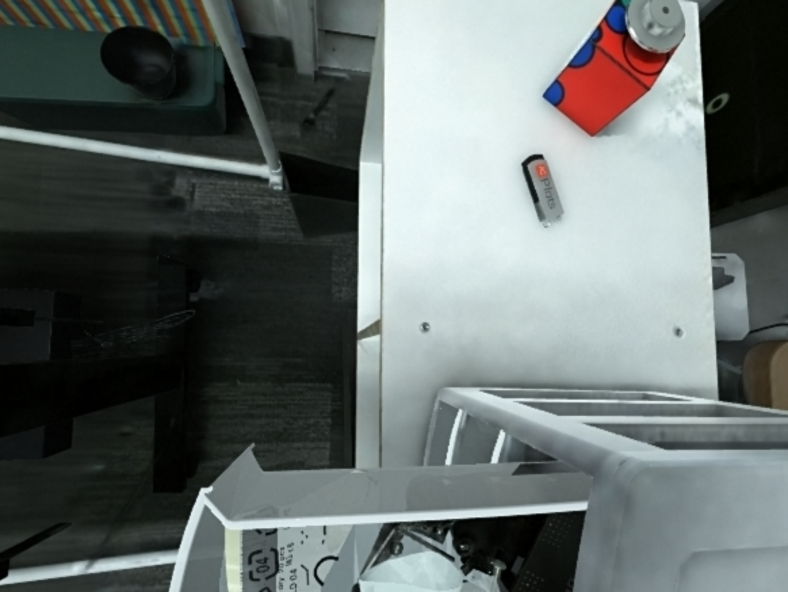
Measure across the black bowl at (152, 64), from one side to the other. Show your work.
Real size ≈ 14.3 cm
Opposite edges: (126, 84), (158, 32)
Size in pixels = √((158 − 126)² + (84 − 32)²) = 61 px
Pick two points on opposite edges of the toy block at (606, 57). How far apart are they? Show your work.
Real size ≈ 5.9 cm
Opposite edges: (583, 39), (648, 91)
Size in pixels = √((648 − 583)² + (91 − 39)²) = 83 px
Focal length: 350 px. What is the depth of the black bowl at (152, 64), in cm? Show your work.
Depth = focal length × real size ÷ size in pixels = 350 × 14.3 ÷ 61 = 82.0 cm
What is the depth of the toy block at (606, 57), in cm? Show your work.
Depth = focal length × real size ÷ size in pixels = 350 × 5.9 ÷ 83 = 24.9 cm
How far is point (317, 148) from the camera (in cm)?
112.0
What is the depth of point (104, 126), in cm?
100.1
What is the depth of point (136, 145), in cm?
104.2
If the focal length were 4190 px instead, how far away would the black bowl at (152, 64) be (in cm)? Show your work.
Depth = focal length × real size ÷ size in pixels = 4190 × 14.3 ÷ 61 = 982.2 cm
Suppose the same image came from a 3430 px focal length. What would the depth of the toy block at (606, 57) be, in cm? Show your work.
Depth = focal length × real size ÷ size in pixels = 3430 × 5.9 ÷ 83 = 243.8 cm
